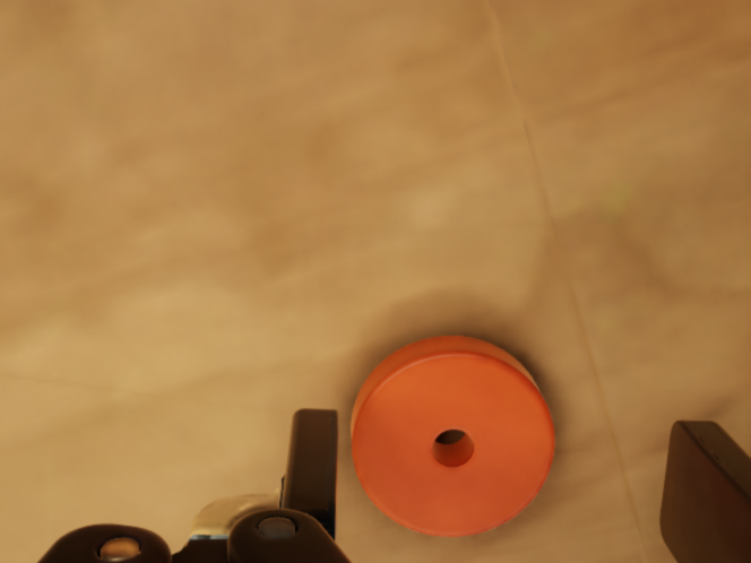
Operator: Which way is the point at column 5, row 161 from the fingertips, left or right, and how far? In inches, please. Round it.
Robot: 3 in to the left
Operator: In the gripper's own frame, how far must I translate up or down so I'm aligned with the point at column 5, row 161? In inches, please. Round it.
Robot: 2 in up
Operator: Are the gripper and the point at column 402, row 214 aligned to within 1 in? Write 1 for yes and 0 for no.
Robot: 0
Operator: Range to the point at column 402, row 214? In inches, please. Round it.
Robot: 7 in
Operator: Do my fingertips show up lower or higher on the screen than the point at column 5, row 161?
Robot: lower
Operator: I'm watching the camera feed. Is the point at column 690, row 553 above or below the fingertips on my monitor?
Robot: below
